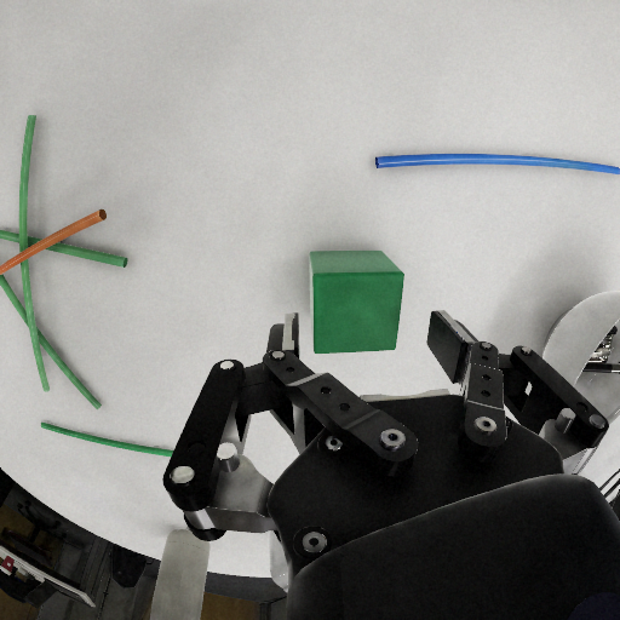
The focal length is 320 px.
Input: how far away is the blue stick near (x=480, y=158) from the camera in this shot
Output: 0.173 m
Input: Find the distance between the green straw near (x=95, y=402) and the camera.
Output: 0.250 m
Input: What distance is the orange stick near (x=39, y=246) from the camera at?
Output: 0.166 m
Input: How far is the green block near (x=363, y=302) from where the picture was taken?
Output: 0.170 m
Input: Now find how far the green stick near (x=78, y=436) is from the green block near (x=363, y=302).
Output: 0.345 m
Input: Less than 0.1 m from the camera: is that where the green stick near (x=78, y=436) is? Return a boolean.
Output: False
